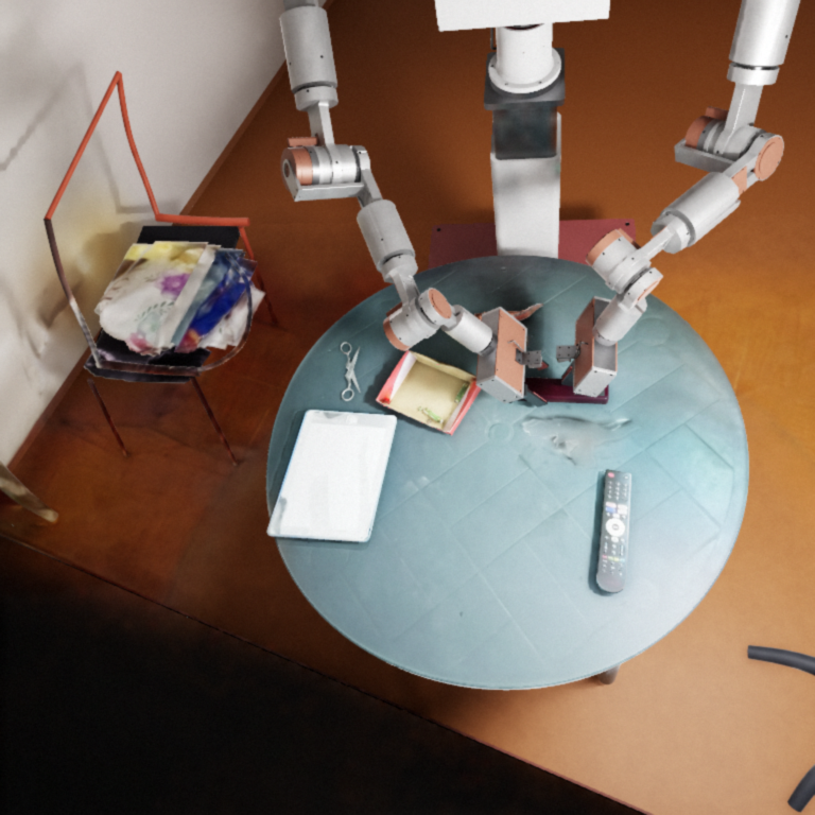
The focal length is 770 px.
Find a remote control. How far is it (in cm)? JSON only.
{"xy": [618, 543], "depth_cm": 131.1}
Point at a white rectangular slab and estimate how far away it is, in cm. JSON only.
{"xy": [336, 479], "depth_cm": 145.3}
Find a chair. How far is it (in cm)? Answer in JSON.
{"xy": [224, 232], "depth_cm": 237.9}
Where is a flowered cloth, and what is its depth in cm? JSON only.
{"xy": [172, 263], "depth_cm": 210.9}
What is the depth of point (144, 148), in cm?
259.4
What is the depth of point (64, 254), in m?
2.397
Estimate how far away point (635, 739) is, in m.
1.809
